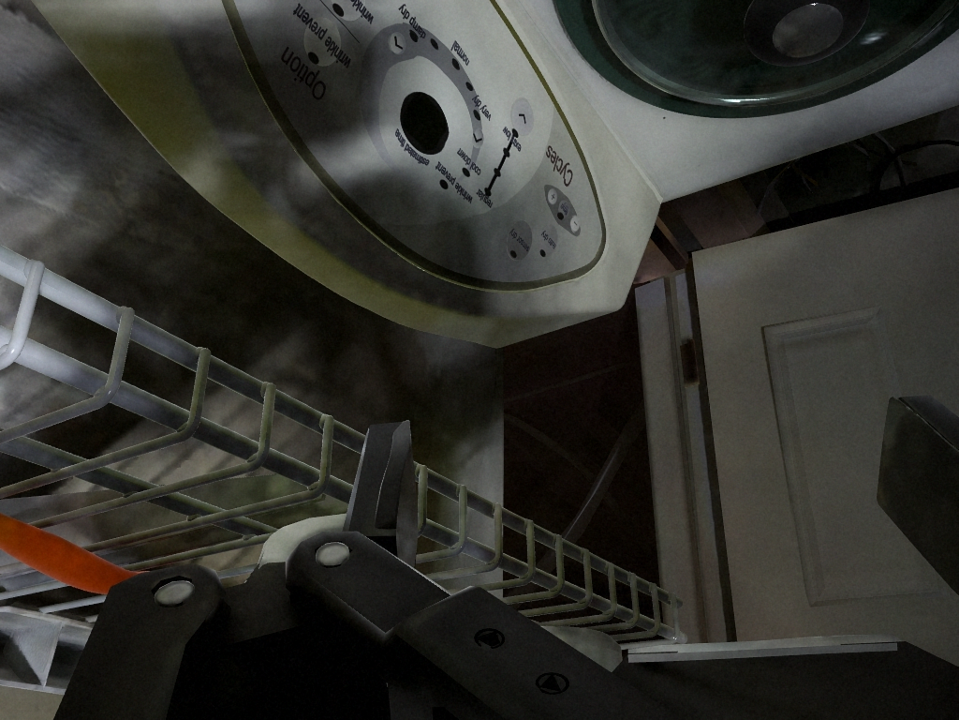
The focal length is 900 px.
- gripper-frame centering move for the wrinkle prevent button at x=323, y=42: left by 8.5cm and up by 5.9cm
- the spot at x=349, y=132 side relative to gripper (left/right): left
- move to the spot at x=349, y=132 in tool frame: left by 7.7cm, up by 2.0cm and forward by 26.2cm
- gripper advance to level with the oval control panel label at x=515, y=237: 34.1cm
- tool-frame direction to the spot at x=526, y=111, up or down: up
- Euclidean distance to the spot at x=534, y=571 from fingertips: 21.0cm
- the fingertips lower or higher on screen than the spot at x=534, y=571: higher
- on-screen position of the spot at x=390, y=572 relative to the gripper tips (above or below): below
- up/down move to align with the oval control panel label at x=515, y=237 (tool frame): down by 4.8cm
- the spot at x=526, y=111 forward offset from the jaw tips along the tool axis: 35.4cm
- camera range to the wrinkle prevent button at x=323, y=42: 38.1cm
